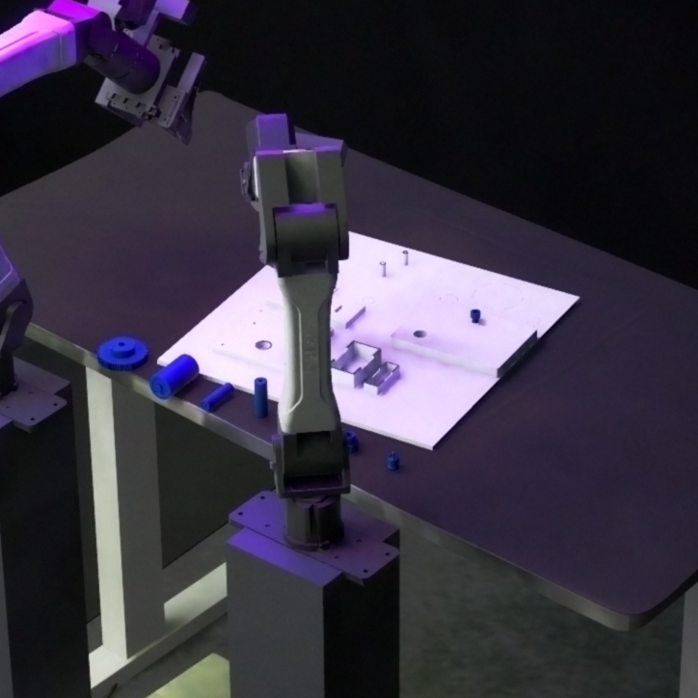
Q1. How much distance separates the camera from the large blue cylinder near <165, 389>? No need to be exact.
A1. About 13 feet

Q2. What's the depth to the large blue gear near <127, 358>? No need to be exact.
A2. About 13 feet

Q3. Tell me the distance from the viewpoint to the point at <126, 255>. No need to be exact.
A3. About 14 feet

